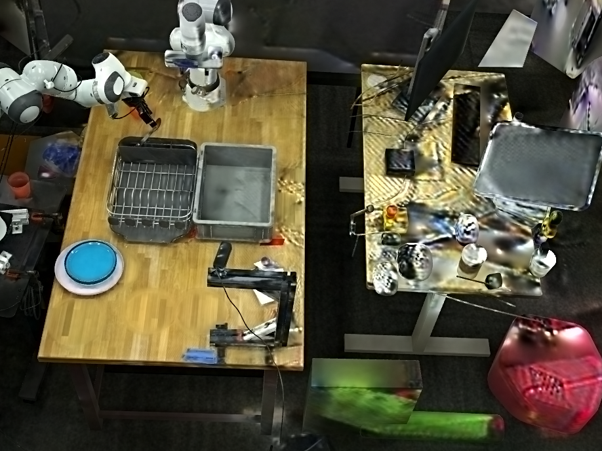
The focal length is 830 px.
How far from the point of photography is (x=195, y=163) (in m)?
3.264

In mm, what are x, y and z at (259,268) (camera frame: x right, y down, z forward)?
(-155, 158, 3064)

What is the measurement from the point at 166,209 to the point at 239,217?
0.281 m

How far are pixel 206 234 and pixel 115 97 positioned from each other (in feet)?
2.015

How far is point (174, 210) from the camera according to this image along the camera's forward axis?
125.16 inches

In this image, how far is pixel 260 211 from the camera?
127.40 inches

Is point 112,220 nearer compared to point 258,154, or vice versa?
point 112,220

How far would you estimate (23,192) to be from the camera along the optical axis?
3.102 m

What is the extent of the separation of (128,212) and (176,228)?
23.1 centimetres

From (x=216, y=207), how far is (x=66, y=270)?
2.041 ft

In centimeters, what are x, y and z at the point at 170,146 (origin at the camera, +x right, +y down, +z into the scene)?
(-51.6, -31.0, 325.7)

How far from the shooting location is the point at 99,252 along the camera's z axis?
9.949ft

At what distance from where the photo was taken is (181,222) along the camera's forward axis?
301.6cm

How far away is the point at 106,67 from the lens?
286.8 centimetres

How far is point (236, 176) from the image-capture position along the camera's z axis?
333.0 centimetres

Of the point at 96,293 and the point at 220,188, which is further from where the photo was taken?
the point at 220,188
